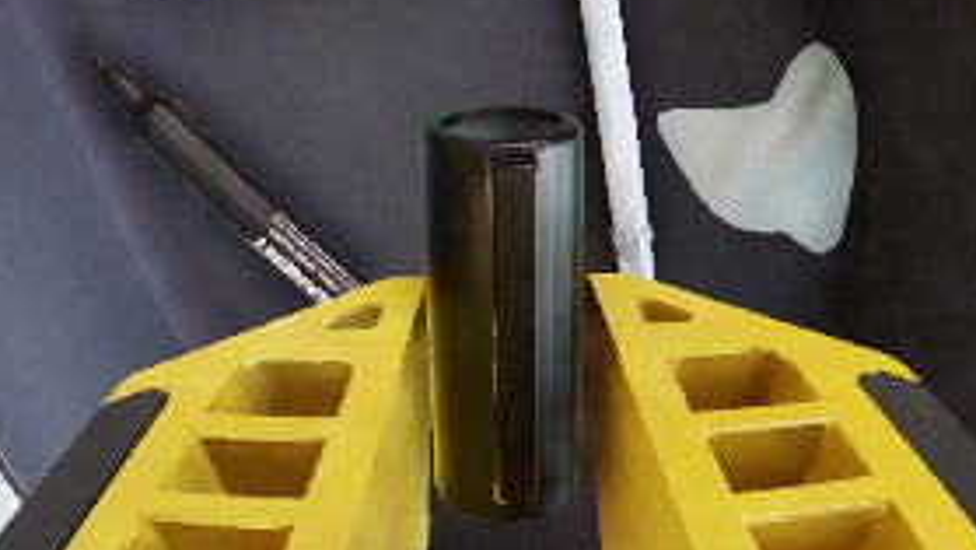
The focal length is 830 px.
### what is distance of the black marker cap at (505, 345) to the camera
8 centimeters.

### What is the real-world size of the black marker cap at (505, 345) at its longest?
5 centimeters.

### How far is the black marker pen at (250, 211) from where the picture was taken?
18 centimeters.

